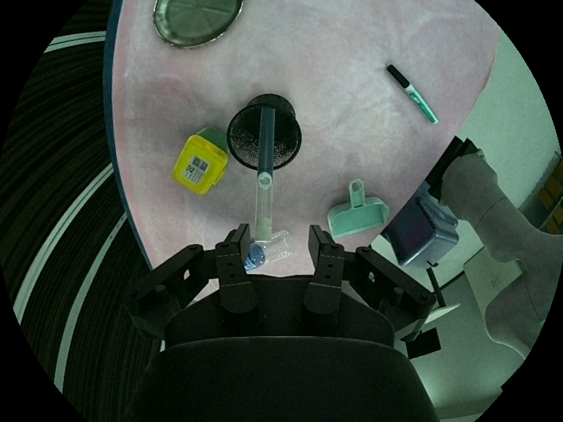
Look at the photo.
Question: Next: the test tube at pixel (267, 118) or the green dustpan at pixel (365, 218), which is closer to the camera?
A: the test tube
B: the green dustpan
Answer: A

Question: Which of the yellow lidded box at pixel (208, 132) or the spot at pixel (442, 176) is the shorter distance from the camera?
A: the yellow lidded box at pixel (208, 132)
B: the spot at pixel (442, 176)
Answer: A

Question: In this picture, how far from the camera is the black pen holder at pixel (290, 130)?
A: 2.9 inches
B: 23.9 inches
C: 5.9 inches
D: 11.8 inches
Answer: D

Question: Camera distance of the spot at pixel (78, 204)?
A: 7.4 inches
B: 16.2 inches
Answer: B

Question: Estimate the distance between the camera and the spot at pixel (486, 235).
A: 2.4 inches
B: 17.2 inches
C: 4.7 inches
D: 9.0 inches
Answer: D

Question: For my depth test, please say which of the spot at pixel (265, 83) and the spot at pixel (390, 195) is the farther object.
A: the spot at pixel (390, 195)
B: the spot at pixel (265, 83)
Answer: A

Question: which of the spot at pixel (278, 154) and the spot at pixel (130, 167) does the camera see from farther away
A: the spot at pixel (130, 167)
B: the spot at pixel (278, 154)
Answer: A

